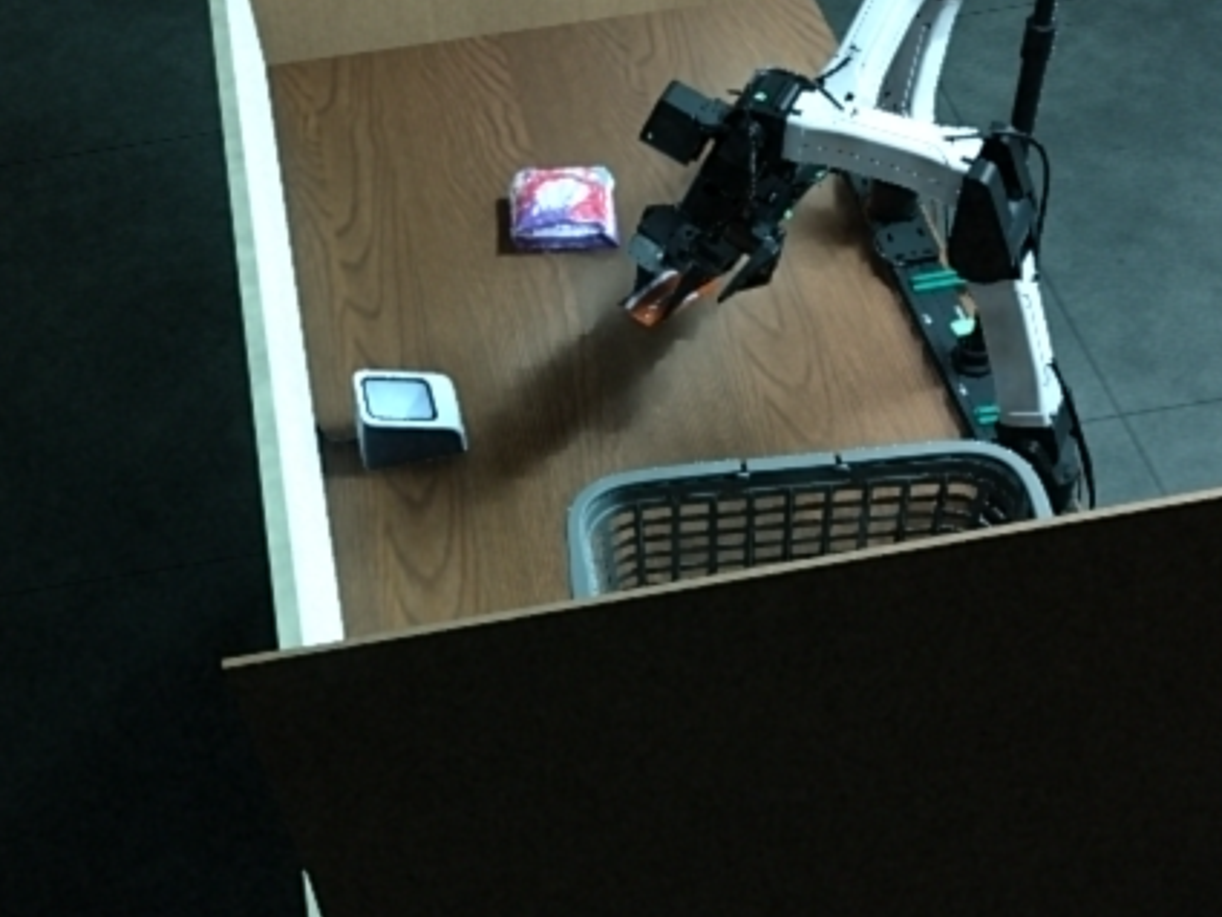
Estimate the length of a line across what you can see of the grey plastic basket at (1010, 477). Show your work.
Real size ≈ 43.5 cm
Edge pixels: (568, 541), (1025, 462)
Size in pixels = √((1025 - 568)² + (541 - 462)²) = 464 px
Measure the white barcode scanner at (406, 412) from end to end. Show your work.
Real size ≈ 10.8 cm
Edge pixels: (399, 372), (416, 460)
Size in pixels = √((416 - 399)² + (460 - 372)²) = 90 px
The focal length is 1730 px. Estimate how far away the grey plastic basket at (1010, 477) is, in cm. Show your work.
Distance = focal length · real size / size in pixels = 1730 · 43.5 / 464 = 162.2 cm
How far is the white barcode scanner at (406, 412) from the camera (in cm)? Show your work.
Distance = focal length · real size / size in pixels = 1730 · 10.8 / 90 = 207.6 cm
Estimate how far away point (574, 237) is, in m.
2.28
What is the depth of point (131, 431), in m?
3.19
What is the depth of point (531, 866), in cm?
114.5
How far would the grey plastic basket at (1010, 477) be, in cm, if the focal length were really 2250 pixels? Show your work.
Distance = focal length · real size / size in pixels = 2250 · 43.5 / 464 = 210.9 cm
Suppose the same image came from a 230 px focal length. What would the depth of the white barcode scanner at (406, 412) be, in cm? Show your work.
Distance = focal length · real size / size in pixels = 230 · 10.8 / 90 = 27.6 cm
